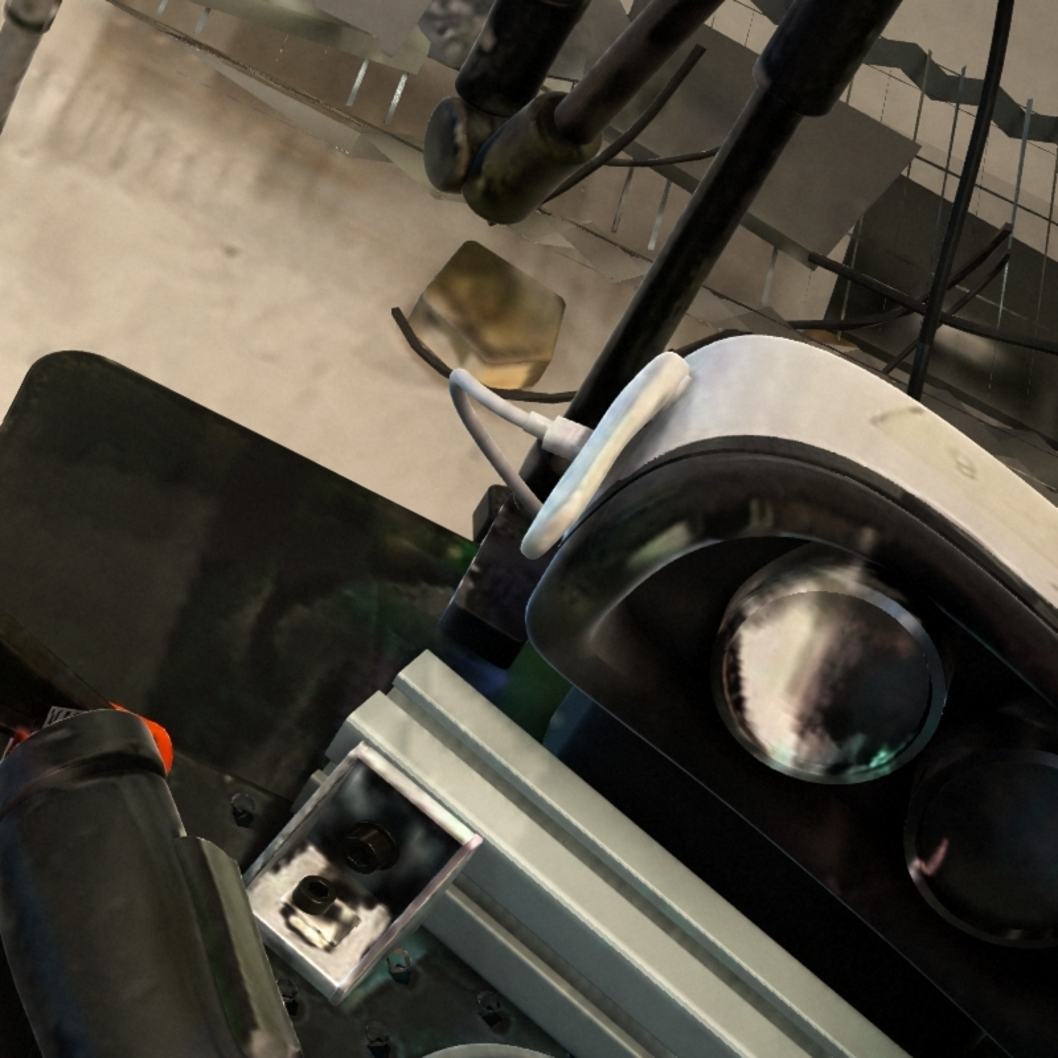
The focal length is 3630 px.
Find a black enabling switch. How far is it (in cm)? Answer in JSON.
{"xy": [114, 980], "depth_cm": 81.1}
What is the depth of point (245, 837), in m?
0.916
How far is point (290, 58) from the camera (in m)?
2.400
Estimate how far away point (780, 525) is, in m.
0.851
